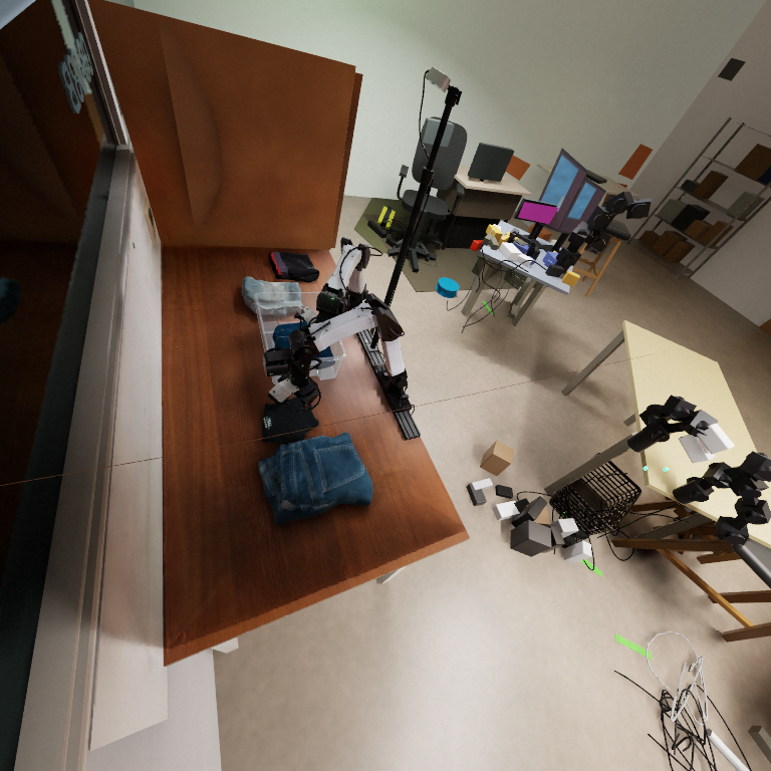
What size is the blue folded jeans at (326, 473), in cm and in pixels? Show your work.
Physical size ≈ 29.5 cm
Opposite edges: (264, 487), (364, 466)
Size in pixels = sqrt((364 - 264)^2 + (487 - 466)^2) = 102 px
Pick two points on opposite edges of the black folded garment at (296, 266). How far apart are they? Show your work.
Physical size ≈ 22.8 cm
Opposite edges: (270, 264), (317, 269)
Size in pixels = sqrt((317 - 270)^2 + (269 - 264)^2) = 47 px
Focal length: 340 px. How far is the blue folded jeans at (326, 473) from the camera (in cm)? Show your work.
Depth = focal length * physical size / size in pixels = 340 * 29.5 / 102 = 98.3 cm
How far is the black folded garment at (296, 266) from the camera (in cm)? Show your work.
Depth = focal length * physical size / size in pixels = 340 * 22.8 / 47 = 164.9 cm
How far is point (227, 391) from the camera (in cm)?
115.9
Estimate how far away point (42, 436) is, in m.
0.502
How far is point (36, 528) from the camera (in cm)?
45.5
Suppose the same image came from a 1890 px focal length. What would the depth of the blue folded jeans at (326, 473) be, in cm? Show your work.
Depth = focal length * physical size / size in pixels = 1890 * 29.5 / 102 = 546.6 cm
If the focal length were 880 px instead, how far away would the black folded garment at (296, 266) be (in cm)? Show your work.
Depth = focal length * physical size / size in pixels = 880 * 22.8 / 47 = 426.9 cm
